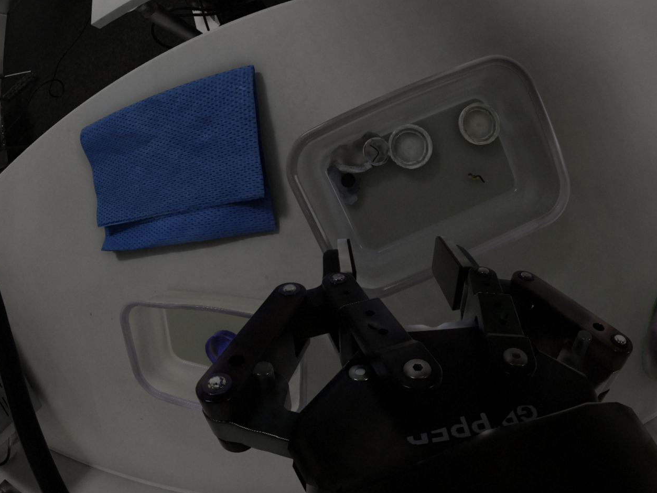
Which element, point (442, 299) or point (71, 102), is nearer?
point (442, 299)

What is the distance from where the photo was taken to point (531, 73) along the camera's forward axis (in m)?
0.198

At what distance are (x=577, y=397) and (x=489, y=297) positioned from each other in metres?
0.044

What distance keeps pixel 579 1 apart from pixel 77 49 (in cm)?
196.4

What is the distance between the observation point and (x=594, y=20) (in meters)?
0.170

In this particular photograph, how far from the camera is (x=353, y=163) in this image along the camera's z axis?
0.225 meters

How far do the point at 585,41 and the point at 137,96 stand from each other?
0.416 meters

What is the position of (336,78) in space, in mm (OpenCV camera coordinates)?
(6, -128, 222)

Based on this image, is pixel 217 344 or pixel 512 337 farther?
pixel 217 344

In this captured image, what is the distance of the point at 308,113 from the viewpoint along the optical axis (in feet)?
0.759

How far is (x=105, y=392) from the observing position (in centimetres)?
35.1

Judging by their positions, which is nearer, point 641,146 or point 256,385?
point 256,385

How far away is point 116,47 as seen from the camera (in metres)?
1.072

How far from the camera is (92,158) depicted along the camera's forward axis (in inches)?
9.92

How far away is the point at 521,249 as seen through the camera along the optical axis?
236mm

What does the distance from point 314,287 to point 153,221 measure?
160 millimetres

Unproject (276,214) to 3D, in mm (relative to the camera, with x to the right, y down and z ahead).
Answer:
(-42, -25, 255)
